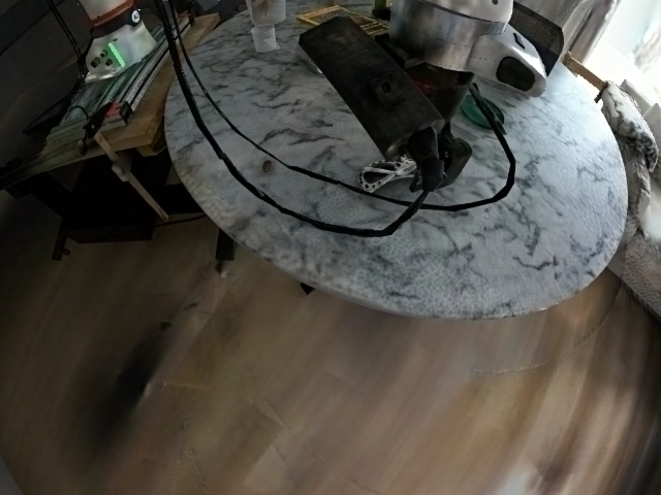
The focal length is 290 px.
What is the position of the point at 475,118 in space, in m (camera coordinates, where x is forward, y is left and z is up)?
(0.395, -0.236, 0.211)

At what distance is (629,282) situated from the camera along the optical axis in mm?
914

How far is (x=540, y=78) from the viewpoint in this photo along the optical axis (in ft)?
0.462

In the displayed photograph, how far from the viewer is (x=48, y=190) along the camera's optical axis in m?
0.931

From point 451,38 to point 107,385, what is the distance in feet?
4.874

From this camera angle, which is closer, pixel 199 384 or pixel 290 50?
pixel 290 50

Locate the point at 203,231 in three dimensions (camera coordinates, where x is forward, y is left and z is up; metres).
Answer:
(1.156, 0.544, 0.069)

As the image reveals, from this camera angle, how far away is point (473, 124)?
1.297 ft

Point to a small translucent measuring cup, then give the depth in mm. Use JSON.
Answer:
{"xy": [265, 34], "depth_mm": 438}

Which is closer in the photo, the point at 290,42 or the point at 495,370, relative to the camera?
the point at 290,42

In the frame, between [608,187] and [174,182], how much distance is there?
1.607m

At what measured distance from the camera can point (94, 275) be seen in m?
1.078

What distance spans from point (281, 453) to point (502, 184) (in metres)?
1.036

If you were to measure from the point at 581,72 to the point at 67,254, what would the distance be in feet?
9.382

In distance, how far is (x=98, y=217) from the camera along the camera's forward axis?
91.4 cm

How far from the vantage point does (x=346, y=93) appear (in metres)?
0.166

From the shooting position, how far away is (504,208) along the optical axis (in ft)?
1.101

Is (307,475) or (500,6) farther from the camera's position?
(307,475)
